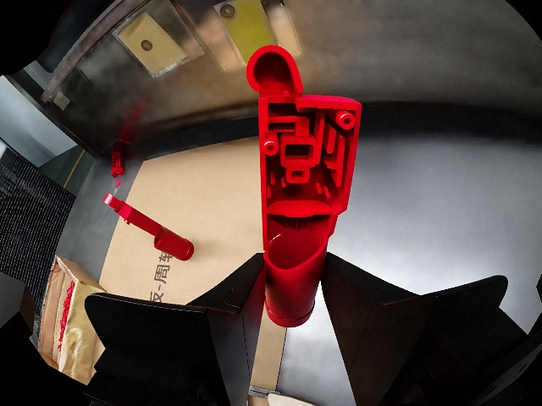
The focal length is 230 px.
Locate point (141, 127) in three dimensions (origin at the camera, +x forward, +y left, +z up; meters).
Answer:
(0.422, 0.273, 0.159)

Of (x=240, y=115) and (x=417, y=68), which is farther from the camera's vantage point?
(x=240, y=115)

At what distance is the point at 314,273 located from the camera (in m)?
0.088

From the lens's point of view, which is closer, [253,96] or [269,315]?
[269,315]

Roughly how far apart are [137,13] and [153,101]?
6.66 inches

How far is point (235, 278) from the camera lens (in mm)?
74

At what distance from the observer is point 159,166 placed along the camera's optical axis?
0.379 m

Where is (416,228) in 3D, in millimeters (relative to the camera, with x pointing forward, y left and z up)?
(194, -139, -25)

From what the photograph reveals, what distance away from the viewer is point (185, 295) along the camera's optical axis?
242mm

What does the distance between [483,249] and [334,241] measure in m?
0.156

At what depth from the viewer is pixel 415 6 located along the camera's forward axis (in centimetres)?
14.2

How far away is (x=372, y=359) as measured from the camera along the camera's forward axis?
0.052 metres

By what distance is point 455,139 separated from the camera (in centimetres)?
21.6

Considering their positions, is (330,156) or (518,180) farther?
(518,180)

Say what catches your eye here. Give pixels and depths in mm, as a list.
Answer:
- red plastic molding (181, 251): 249 mm

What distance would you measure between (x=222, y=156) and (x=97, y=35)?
27.5 cm

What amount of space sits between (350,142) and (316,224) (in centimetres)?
4.0

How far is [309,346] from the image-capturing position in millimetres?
180
